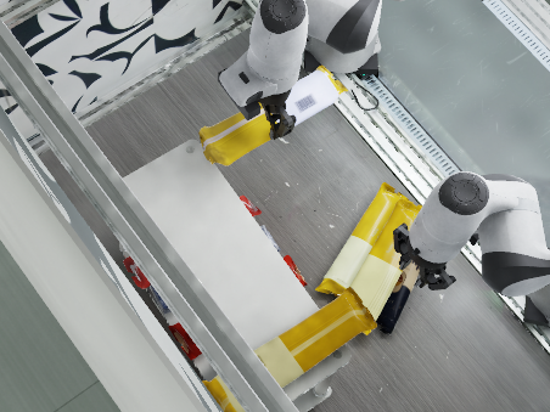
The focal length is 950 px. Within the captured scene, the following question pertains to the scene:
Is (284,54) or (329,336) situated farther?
(329,336)

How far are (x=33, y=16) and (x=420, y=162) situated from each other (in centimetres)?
89.8

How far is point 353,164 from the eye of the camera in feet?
6.984

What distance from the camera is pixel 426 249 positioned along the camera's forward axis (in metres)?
1.486

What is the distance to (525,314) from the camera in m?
2.001

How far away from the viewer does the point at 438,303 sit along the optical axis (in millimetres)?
2017

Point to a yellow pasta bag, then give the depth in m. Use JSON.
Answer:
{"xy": [377, 216], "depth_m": 2.040}

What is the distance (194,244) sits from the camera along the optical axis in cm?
166.2

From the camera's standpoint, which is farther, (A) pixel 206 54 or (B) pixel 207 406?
(A) pixel 206 54

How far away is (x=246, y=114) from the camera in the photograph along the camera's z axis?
154.2 centimetres

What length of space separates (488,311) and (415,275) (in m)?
0.176

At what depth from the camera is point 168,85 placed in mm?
2175

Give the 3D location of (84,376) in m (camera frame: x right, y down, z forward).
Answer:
(-0.536, 0.479, 2.663)

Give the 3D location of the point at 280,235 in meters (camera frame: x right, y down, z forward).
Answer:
(0.012, 0.063, 2.052)

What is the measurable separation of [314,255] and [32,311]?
1.060 m

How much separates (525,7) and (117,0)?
1.016 metres

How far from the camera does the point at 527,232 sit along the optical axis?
1392mm
